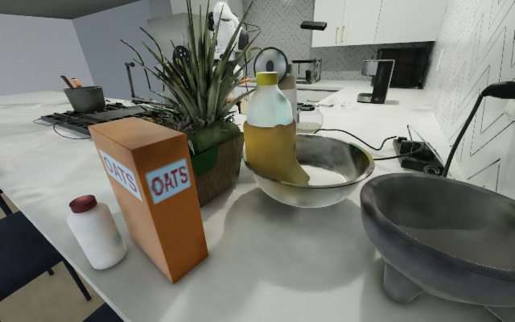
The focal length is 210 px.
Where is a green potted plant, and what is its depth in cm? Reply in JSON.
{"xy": [202, 100], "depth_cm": 42.1}
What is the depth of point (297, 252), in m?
0.35
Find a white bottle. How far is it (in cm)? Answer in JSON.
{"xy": [92, 214], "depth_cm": 30.2}
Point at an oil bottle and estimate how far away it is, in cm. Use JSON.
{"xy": [273, 155], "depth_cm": 38.3}
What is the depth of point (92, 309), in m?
1.15
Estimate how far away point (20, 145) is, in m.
0.86
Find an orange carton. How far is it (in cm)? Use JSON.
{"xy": [164, 233], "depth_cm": 27.0}
